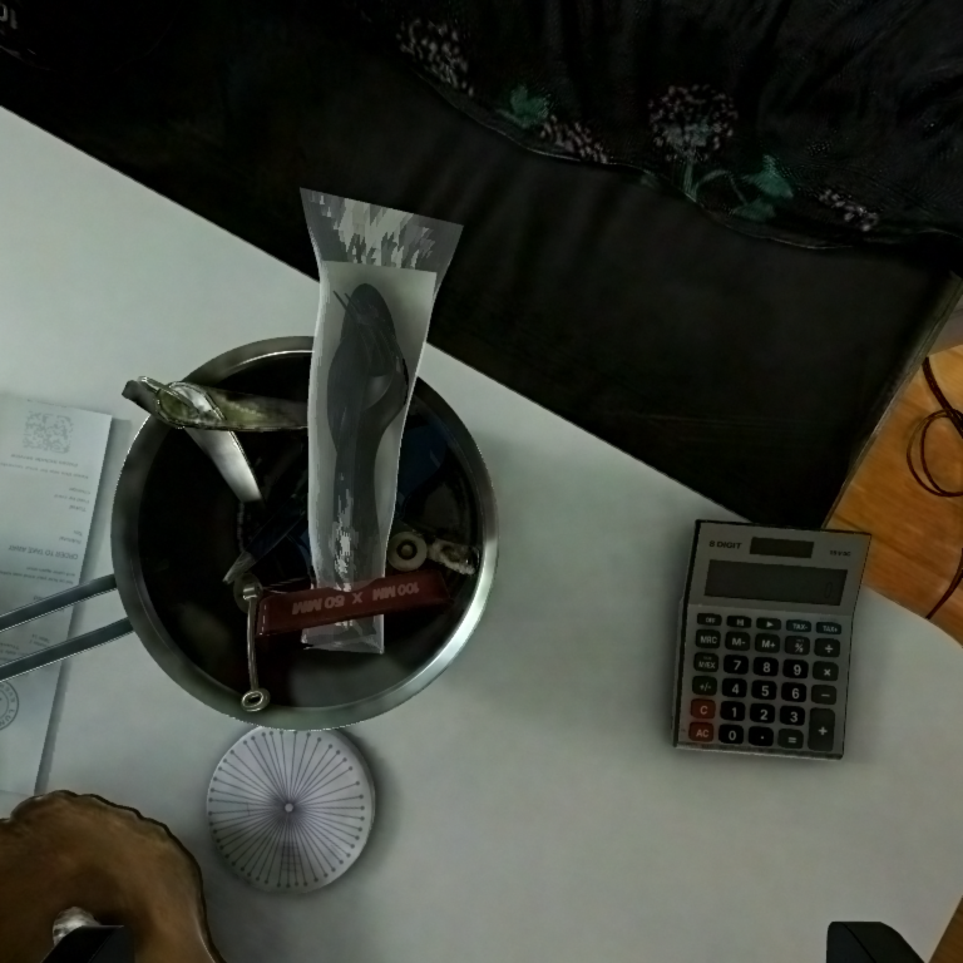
1. Could you tell me how far to the left or right the plastic packaging at (354, 385) is from the fingers?
2.1 inches left
2. distance gripper fingertips→the calculator at (776, 636)?
11.5 inches
3. What is the up/down distance the TCP must travel in the tool frame to align with the plastic packaging at (354, 385)?
3.7 inches up
